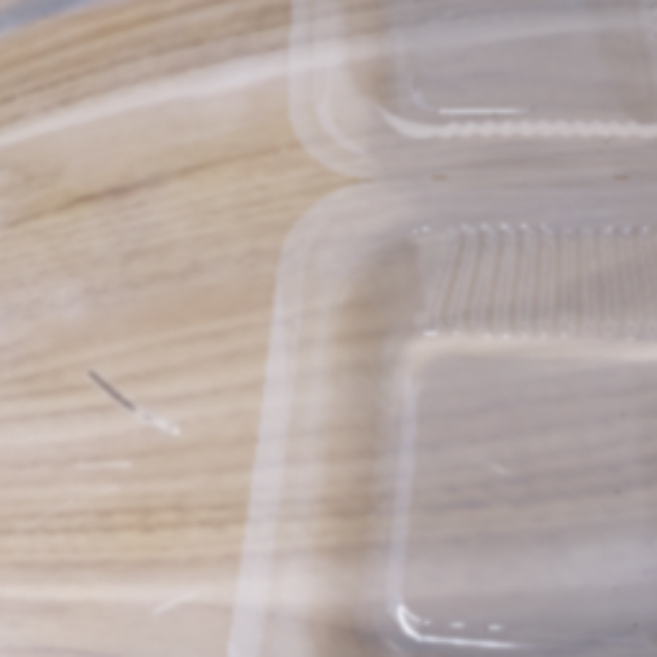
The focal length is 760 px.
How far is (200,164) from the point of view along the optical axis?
248mm

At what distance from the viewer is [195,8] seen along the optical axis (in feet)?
0.92

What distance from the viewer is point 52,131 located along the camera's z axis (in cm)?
27.0

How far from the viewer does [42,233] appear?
25.1cm

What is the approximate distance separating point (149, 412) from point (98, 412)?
0.67 inches

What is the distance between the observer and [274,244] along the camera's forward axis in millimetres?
230

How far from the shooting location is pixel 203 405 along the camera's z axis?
21.4cm

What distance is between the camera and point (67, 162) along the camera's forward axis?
26.2 cm

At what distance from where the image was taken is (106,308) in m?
0.23

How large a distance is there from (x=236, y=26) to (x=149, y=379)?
141mm

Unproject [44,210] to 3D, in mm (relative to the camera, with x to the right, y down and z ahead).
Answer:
(-99, -43, 255)

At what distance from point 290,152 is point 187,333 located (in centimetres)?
6.9

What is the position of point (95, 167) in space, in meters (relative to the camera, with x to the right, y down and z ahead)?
(-0.081, -0.059, 0.258)
